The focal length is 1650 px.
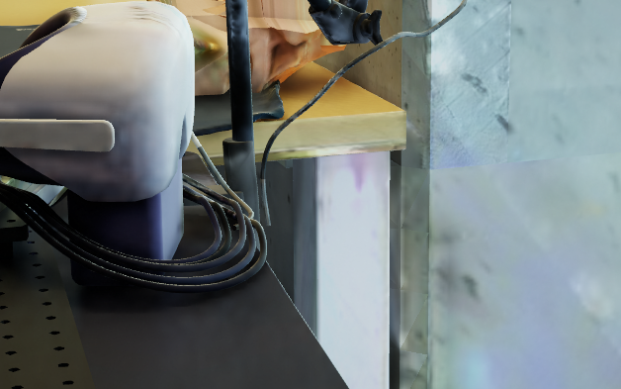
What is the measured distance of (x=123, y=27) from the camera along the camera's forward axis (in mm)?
1002

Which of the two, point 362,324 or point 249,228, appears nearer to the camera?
point 249,228

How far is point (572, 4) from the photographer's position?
1.55 m

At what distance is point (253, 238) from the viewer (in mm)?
1082

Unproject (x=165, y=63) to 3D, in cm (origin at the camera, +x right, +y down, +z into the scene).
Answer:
(-8.6, -7.8, 97.8)

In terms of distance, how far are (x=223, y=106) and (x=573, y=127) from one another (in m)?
0.34

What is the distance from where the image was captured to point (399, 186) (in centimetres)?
156.5

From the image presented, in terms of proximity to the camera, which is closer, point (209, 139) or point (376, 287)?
point (209, 139)

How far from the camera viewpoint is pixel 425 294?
5.170 ft

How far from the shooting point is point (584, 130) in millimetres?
1587

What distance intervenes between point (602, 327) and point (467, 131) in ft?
0.86

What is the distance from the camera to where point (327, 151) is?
149.8cm

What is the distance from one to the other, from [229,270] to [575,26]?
2.123 feet

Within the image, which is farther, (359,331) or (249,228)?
(359,331)

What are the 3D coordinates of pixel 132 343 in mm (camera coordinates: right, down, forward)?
(-100, 84, 927)

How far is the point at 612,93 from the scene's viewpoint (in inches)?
62.48

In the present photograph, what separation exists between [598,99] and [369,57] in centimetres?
22.6

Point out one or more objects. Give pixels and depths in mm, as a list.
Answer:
- vr headset [97, 83]: 958 mm
